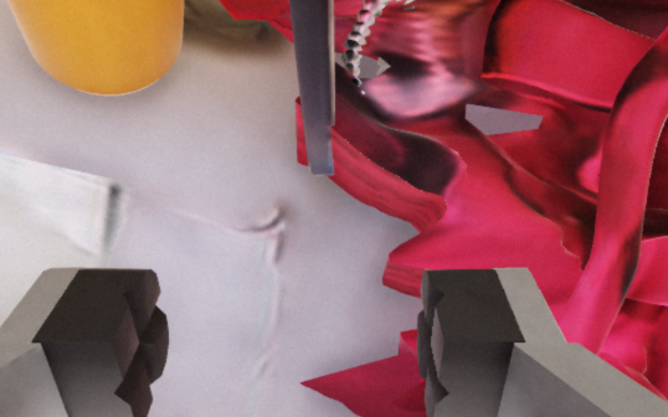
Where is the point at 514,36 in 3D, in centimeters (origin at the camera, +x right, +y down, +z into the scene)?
(6.2, -5.9, 19.0)

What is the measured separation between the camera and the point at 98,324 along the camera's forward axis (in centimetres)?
6.7

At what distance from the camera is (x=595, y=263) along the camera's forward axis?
5.36 inches

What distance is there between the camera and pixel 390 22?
0.21 metres

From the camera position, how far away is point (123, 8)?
0.528ft

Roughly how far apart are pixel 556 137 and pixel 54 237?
0.17 meters

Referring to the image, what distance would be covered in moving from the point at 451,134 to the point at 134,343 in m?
0.14

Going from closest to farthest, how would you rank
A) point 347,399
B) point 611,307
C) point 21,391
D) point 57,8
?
point 21,391, point 611,307, point 57,8, point 347,399

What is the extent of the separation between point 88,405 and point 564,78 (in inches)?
6.85

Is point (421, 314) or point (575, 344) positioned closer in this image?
point (575, 344)

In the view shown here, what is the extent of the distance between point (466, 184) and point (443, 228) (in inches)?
0.64

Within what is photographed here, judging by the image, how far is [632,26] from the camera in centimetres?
21.6

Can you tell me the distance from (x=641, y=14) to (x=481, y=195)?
112mm

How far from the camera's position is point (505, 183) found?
173 millimetres

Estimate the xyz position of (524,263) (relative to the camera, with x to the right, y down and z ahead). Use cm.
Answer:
(5.2, 1.5, 15.1)

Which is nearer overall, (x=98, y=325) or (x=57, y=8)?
(x=98, y=325)

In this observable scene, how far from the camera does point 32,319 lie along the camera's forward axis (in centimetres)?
6.8

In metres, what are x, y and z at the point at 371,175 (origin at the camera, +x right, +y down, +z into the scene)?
(0.012, -0.010, 0.176)

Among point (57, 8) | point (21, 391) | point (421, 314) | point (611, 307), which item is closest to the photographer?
point (21, 391)

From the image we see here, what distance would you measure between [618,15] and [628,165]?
3.66 inches

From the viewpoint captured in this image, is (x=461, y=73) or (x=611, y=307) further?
(x=461, y=73)

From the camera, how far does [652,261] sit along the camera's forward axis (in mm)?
163

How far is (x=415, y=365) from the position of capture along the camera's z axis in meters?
0.17
